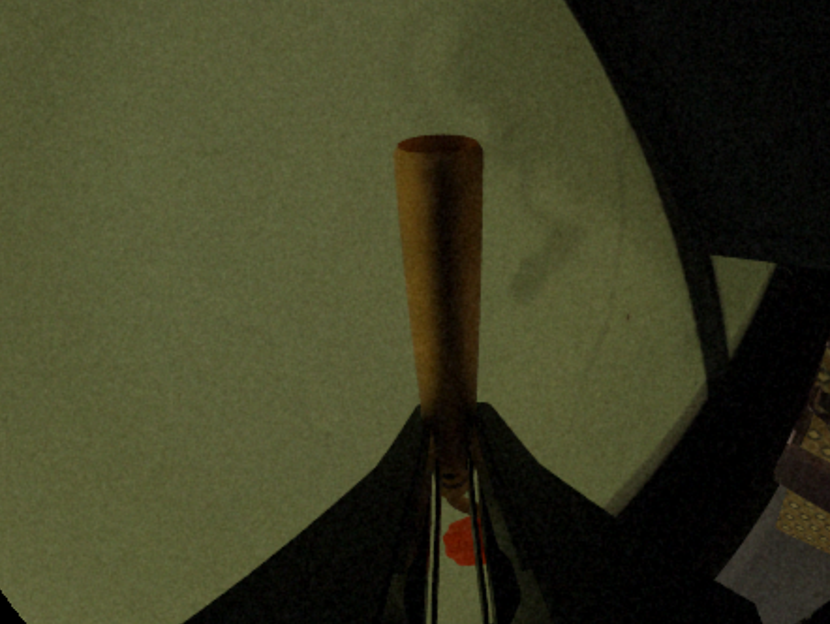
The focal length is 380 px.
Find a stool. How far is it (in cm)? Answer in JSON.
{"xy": [800, 472], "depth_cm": 57.0}
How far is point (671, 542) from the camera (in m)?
0.348
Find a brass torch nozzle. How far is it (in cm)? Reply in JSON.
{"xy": [449, 311], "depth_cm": 5.7}
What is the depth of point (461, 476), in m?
0.094
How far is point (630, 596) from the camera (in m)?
0.026
